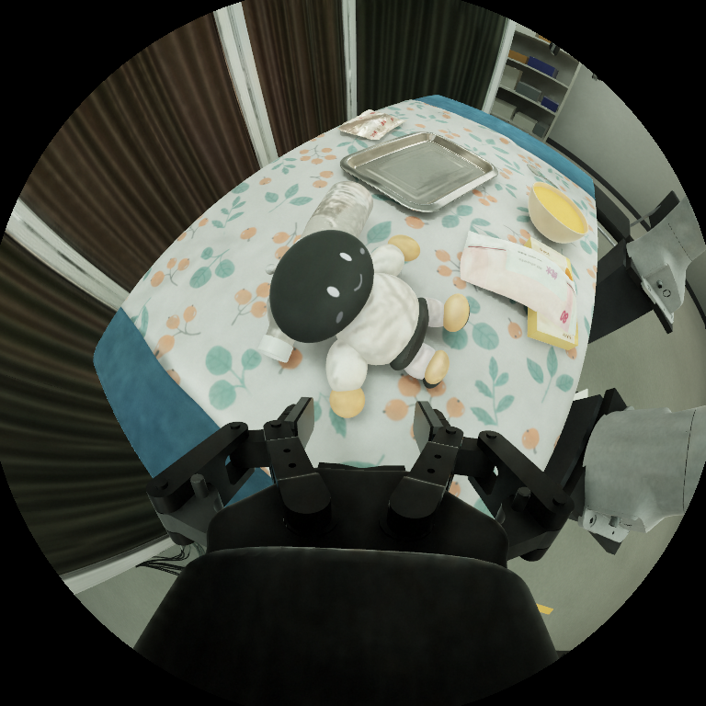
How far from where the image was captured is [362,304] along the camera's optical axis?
0.172m

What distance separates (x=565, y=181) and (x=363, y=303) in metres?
0.688

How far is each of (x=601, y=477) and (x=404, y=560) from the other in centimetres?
32.6

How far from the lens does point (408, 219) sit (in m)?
0.303

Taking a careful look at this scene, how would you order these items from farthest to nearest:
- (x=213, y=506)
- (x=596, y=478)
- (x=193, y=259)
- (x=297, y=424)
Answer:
(x=193, y=259) > (x=596, y=478) > (x=297, y=424) > (x=213, y=506)

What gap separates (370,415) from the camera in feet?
0.758

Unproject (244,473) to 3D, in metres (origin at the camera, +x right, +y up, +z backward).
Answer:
(-0.049, -0.054, -0.098)

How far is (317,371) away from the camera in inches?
9.59

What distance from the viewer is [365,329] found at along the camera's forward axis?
0.614ft

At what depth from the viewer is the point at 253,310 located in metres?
0.266

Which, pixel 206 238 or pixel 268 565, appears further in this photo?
pixel 206 238

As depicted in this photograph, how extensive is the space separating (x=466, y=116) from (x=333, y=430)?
2.825 feet

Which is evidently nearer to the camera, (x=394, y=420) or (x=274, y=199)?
(x=394, y=420)

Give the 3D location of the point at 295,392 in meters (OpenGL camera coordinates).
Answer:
(-0.055, -0.038, -0.238)

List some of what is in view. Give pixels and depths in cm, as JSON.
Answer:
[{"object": "silver metal tray", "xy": [447, 169], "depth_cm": 34.0}, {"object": "yellow soup bowl", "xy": [557, 216], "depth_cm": 25.9}]

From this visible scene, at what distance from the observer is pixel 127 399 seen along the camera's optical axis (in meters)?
0.237

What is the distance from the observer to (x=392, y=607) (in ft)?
0.053

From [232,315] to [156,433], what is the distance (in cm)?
17.0
